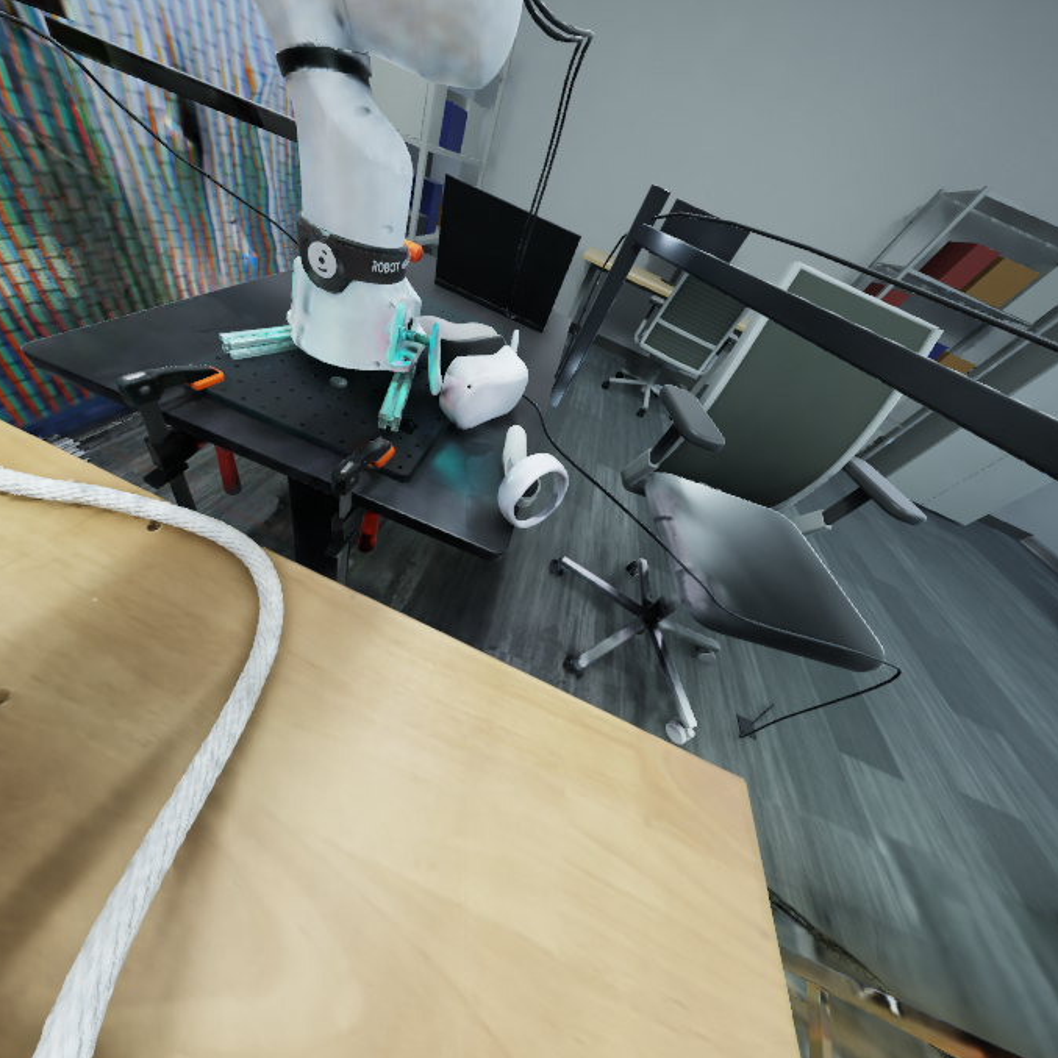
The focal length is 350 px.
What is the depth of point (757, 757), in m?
1.111
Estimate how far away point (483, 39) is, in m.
0.284
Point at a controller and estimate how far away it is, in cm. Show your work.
Location: (514, 471)
Opposite edges: (498, 506), (546, 453)
Apparent size = √((546 − 498)² + (506 − 453)²) = 72 px
Actual size ≈ 8.3 cm
Distance = focal length × actual size ÷ apparent size = 350 × 8.3 ÷ 72 = 40.3 cm
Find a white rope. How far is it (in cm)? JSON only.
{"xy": [102, 965], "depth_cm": 13.1}
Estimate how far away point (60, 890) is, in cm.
17.1
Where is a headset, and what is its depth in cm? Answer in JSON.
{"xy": [460, 385], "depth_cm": 48.0}
